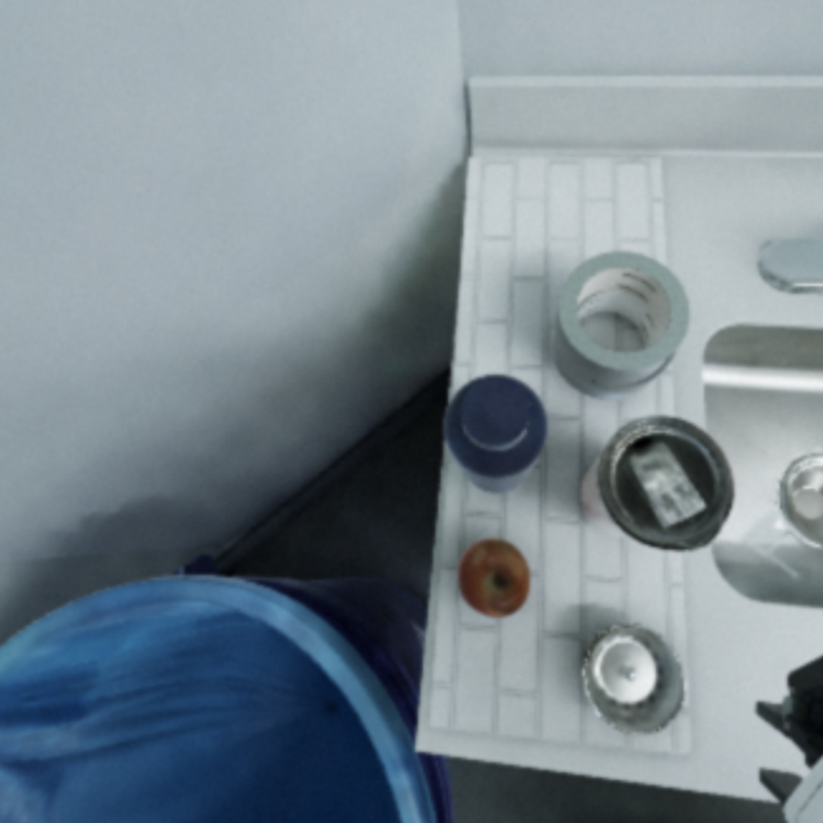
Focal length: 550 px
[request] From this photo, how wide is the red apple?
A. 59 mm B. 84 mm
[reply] A
